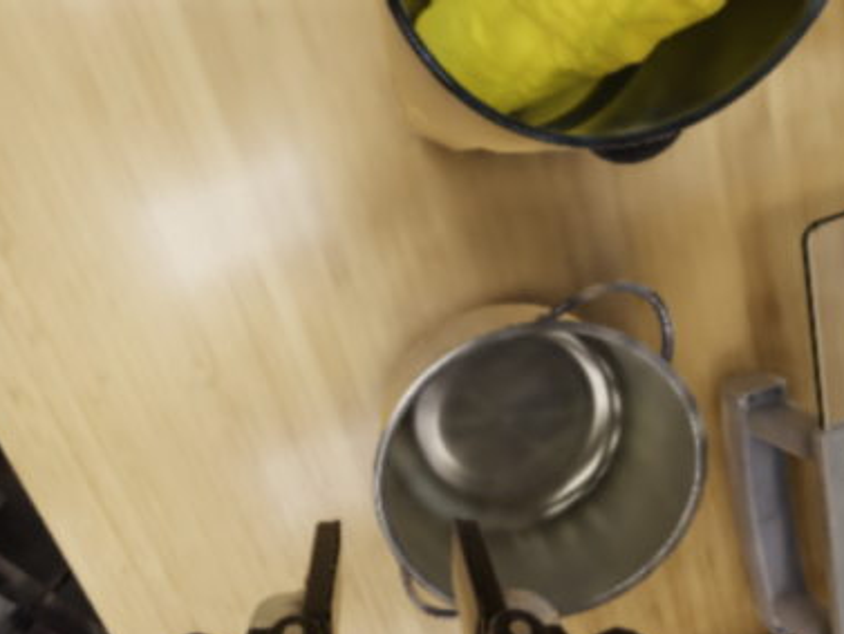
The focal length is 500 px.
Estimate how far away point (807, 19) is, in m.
0.079
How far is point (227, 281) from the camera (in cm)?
21.9
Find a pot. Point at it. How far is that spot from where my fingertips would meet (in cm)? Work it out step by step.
Where the fingertips would meet: pixel (397, 543), depth ≈ 15.4 cm
Pot: pixel (607, 435), depth ≈ 23.5 cm
Forward = object depth − fingertip depth = 23.5 − 15.4 = 8.1 cm
Right of the fingertips ≈ 10.2 cm
Down from the fingertips ≈ -1.4 cm
Total distance = √(forward² + right² + down²) = √(8.1² + 10.2² + (-1.4)²) = 13.1 cm
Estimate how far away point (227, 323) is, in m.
0.223
